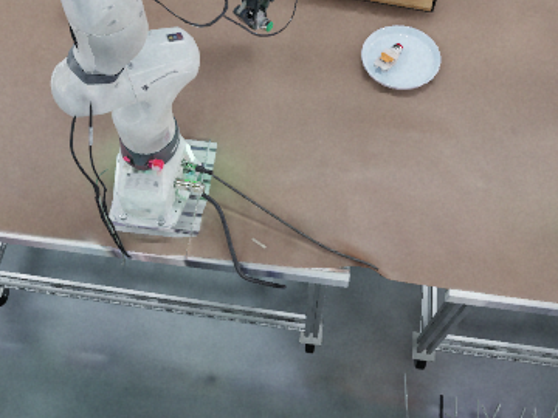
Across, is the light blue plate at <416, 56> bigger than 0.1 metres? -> yes
